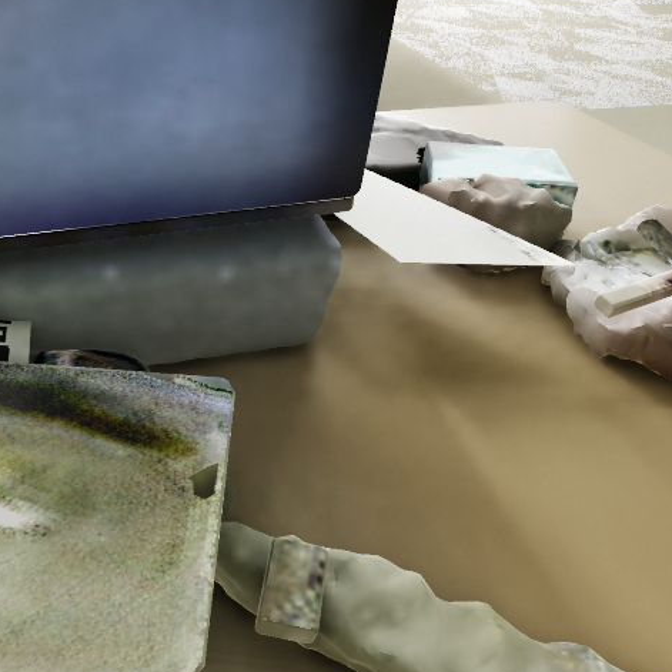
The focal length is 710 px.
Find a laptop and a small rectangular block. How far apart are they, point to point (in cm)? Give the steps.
Laptop: at (244, 34), depth ≈ 44.2 cm
Small rectangular block: at (290, 575), depth ≈ 35.9 cm
Difference across the image ≈ 30.7 cm
Depth difference = 44.2 − 35.9 = 8.3 cm
Straight-line distance = √(difference across the image² + depth difference²) = √(30.7² + 8.3²) = 31.8 cm
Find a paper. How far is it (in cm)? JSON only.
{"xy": [380, 207], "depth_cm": 65.8}
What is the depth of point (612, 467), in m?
0.521
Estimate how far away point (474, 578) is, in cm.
43.4
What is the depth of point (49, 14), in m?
0.399
